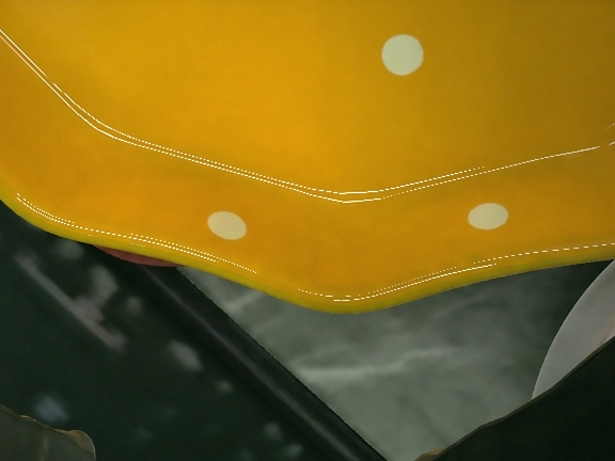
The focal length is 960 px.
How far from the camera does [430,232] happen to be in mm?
157

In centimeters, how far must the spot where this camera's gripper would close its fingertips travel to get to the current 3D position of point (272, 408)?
11.4

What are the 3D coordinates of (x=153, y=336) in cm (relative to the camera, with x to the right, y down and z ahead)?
(-3.1, 2.2, 19.4)

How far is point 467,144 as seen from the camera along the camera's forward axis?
16.2 centimetres

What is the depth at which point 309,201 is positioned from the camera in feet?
0.537

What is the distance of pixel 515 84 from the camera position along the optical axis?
6.27 inches

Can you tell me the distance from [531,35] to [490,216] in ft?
0.099

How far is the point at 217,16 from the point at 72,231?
0.043 metres

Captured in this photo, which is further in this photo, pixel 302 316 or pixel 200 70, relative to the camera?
pixel 302 316

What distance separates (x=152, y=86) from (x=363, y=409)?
0.270 ft

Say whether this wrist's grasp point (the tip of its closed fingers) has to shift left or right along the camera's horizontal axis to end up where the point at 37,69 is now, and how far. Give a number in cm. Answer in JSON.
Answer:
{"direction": "left", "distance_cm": 4.0}

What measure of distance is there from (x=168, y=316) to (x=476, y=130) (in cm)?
7.4

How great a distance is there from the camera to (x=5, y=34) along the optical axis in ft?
0.524

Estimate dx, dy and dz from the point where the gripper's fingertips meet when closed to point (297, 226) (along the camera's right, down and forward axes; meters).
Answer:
(0.004, -0.019, 0.073)

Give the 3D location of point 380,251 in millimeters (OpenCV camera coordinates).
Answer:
(12, 3, 157)

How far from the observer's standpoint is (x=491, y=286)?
0.196 metres

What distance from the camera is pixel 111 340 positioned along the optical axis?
7.64 inches

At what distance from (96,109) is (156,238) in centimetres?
2.8

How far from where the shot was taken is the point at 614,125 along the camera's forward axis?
0.525 ft

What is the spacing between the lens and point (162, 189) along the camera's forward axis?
0.520ft

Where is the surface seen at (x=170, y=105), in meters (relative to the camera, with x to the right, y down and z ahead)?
(-0.023, -0.021, 0.162)

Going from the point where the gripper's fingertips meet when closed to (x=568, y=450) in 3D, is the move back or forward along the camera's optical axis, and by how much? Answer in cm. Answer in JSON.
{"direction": "back", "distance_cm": 4.2}

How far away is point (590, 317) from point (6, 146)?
9.8 cm

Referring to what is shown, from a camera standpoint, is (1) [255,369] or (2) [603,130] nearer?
(2) [603,130]
